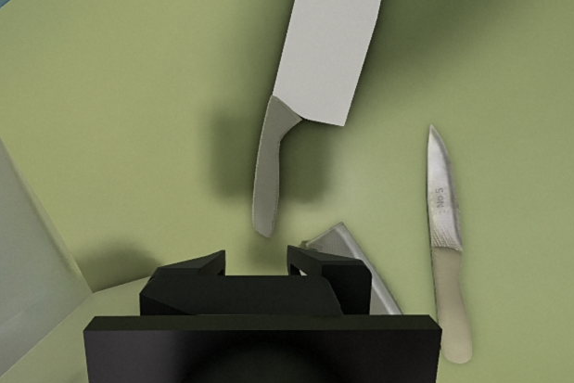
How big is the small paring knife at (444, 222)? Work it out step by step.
Real size ≈ 21.8 cm
Endpoints: (436, 130), (457, 363)
Apparent size = √((457 - 436)² + (363 - 130)²) = 234 px
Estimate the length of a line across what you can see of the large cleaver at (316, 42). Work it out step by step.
Real size ≈ 6.5 cm
Endpoints: (286, 35), (365, 55)
Apparent size = √((365 - 286)² + (55 - 35)²) = 81 px
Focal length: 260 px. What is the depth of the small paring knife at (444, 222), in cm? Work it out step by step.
Depth = focal length · real size / apparent size = 260 · 21.8 / 234 = 24.2 cm
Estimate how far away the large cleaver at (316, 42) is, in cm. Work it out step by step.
Depth = focal length · real size / apparent size = 260 · 6.5 / 81 = 20.9 cm
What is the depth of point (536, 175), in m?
0.21
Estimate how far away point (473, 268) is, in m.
0.24
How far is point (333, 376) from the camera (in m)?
0.07
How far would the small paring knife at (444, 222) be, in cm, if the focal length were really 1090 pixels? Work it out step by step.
Depth = focal length · real size / apparent size = 1090 · 21.8 / 234 = 101.5 cm
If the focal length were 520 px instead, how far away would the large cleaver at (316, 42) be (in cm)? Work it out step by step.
Depth = focal length · real size / apparent size = 520 · 6.5 / 81 = 41.7 cm
